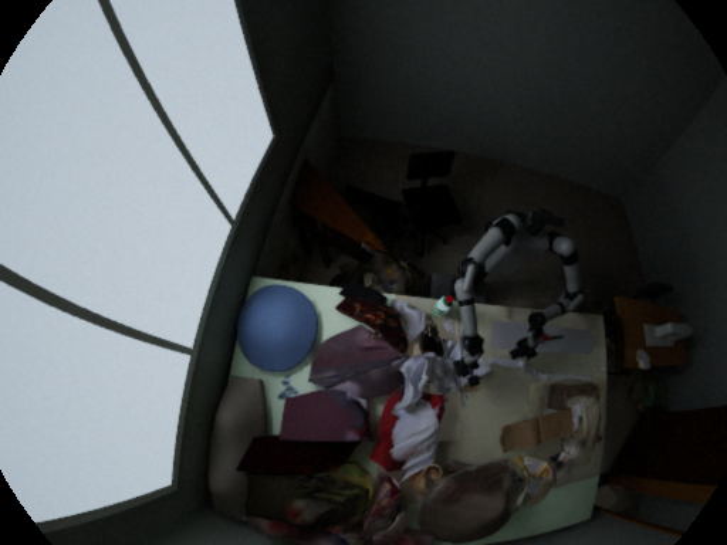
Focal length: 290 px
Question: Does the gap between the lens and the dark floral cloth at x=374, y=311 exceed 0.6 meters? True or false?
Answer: True

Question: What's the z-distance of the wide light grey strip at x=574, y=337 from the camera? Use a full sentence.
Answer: The image puts the wide light grey strip at x=574, y=337 at a depth of 1.312 meters.

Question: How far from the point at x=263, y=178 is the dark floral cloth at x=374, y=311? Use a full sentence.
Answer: The distance from the dark floral cloth at x=374, y=311 to the point at x=263, y=178 is 0.938 meters.

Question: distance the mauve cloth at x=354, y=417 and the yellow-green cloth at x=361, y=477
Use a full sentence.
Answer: The yellow-green cloth at x=361, y=477 lies at a distance from the mauve cloth at x=354, y=417 of about 0.272 meters.

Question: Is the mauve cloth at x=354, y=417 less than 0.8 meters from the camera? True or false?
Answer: False

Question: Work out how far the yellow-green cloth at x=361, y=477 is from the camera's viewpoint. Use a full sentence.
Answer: Judging by eye, the yellow-green cloth at x=361, y=477 is 0.966 meters from the camera.

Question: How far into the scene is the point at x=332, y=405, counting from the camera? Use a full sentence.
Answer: The point at x=332, y=405 appears at a camera distance of 1.095 meters.

